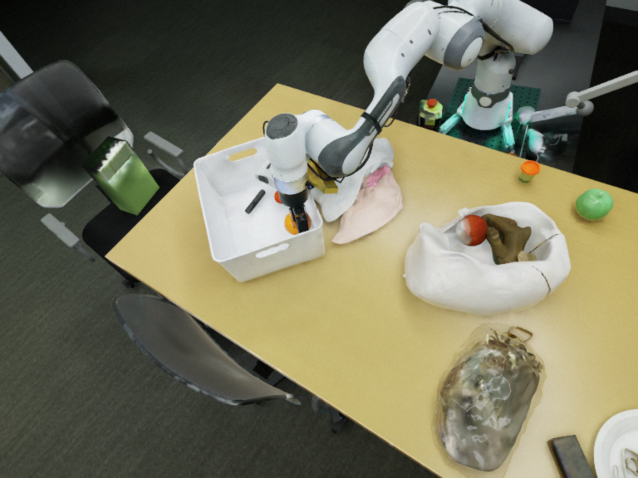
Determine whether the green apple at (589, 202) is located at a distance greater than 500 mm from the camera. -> Yes
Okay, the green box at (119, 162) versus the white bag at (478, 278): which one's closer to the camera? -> It looks like the white bag is nearer.
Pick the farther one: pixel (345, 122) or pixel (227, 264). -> That would be pixel (345, 122).
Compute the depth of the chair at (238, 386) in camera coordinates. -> I'd say 920 mm.
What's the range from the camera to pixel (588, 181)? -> It's roughly 1166 mm from the lens.
